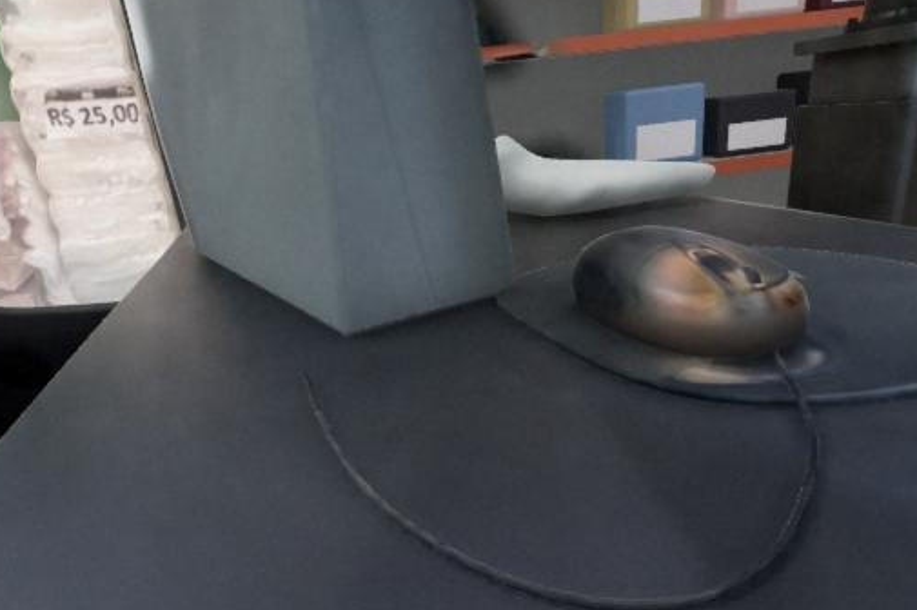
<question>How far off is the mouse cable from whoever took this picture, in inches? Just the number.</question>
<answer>4.6</answer>
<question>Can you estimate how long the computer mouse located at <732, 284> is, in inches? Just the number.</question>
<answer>3.7</answer>
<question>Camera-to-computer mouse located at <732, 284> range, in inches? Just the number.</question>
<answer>8.3</answer>
